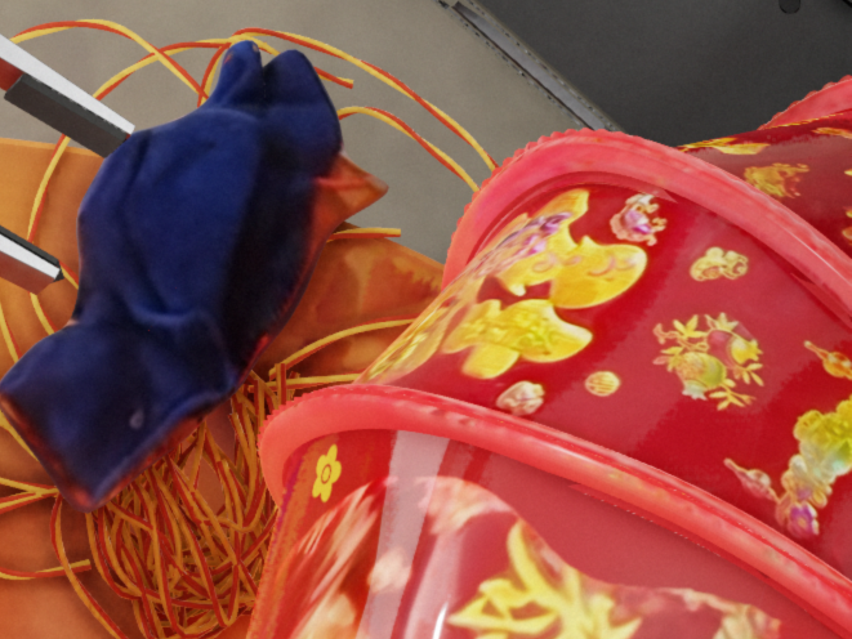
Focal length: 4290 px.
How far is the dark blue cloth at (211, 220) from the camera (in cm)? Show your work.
Real size ≈ 23.2 cm
Edge pixels: (34, 456), (319, 77)
Apparent size = sqrt((319 - 34)^2 + (456 - 77)^2) = 474 px
Depth = focal length * real size / apparent size = 4290 * 23.2 / 474 = 210.0 cm
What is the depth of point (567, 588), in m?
1.61
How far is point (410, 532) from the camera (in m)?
1.63
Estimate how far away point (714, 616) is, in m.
1.60
